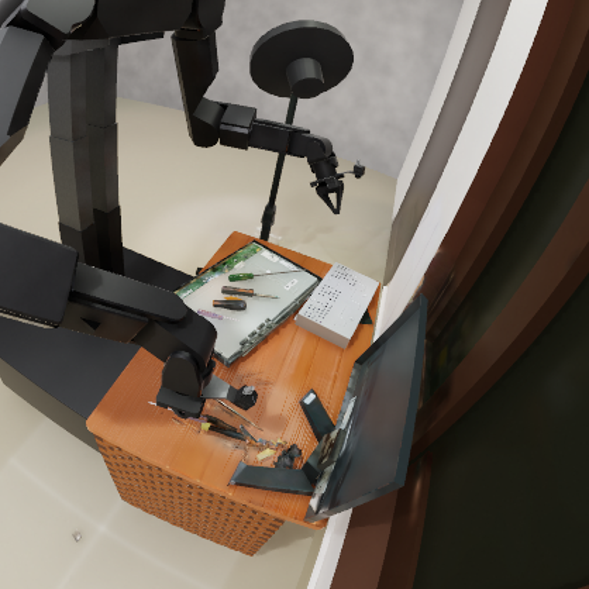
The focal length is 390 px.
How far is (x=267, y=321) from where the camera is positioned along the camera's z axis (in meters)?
0.86

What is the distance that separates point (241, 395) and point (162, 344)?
0.472ft

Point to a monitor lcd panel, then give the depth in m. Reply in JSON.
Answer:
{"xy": [231, 345], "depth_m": 0.798}

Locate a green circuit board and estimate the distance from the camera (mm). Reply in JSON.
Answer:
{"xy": [221, 268], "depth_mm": 969}

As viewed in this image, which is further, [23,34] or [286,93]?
[286,93]

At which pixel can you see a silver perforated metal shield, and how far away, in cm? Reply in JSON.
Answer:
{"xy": [347, 296], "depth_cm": 97.1}

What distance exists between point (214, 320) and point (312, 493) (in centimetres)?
41.7

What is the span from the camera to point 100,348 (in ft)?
3.21

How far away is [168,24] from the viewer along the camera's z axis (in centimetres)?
57.5

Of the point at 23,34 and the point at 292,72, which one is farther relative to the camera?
the point at 292,72

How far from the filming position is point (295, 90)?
106.4cm

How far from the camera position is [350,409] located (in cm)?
70.6

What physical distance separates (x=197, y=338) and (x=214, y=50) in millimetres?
689

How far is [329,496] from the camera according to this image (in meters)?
0.57

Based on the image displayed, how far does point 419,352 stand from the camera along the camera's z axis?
1.895ft

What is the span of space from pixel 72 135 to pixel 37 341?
607 millimetres

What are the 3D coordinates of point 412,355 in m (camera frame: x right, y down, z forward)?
(0.191, 0.098, 0.615)

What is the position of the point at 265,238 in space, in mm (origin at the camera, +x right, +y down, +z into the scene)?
(-110, -214, 1503)

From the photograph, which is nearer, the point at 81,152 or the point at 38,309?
the point at 38,309

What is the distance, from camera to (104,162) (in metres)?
0.77
